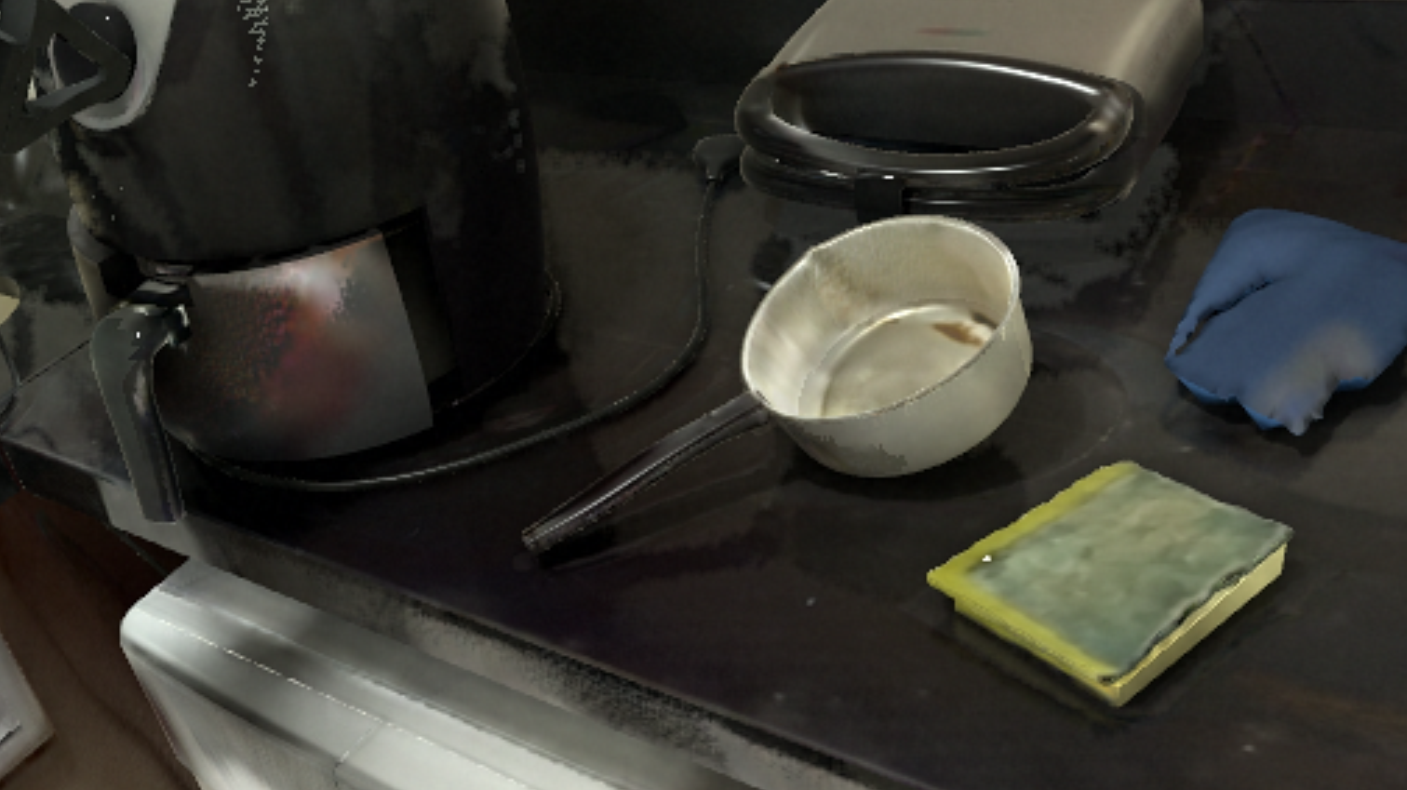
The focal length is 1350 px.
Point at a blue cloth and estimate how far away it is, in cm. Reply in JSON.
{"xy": [1268, 339], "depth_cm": 61.5}
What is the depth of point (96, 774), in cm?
97.1
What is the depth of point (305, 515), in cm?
70.2
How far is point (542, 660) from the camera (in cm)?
59.7
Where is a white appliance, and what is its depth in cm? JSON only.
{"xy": [283, 732], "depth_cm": 72.0}
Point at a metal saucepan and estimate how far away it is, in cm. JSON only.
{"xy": [928, 358], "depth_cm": 65.9}
